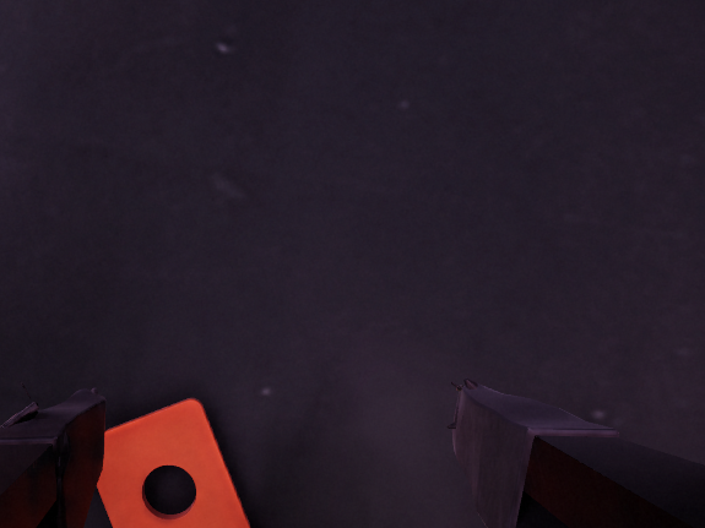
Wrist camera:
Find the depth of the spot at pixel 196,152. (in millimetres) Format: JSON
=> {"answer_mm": 198}
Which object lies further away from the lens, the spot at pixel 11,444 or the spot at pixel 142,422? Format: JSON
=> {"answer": "spot at pixel 142,422"}
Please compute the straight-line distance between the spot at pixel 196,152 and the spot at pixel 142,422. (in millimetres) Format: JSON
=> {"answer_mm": 65}
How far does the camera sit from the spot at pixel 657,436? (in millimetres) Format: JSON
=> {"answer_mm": 210}
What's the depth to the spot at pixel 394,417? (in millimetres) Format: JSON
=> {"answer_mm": 201}
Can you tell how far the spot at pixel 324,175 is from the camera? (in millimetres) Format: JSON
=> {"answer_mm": 203}
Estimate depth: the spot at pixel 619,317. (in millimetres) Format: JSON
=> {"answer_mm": 210}
